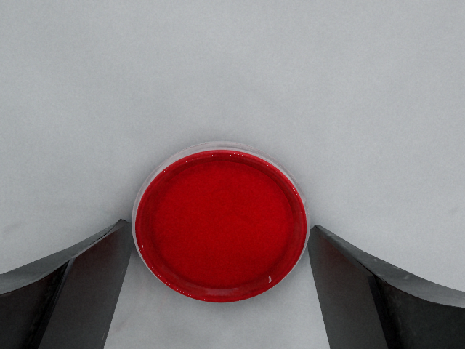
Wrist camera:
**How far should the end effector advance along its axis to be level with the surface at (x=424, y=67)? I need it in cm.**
Approx. 4.0 centimetres.

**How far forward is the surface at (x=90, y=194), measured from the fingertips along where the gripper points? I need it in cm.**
Approx. 1.0 centimetres.

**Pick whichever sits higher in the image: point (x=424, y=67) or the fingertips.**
Point (x=424, y=67).

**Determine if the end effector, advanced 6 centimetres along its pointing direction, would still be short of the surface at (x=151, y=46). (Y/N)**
N.

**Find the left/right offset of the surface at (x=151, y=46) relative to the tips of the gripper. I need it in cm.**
2.7 centimetres to the left.

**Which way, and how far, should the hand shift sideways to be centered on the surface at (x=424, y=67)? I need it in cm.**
8.9 centimetres to the right.

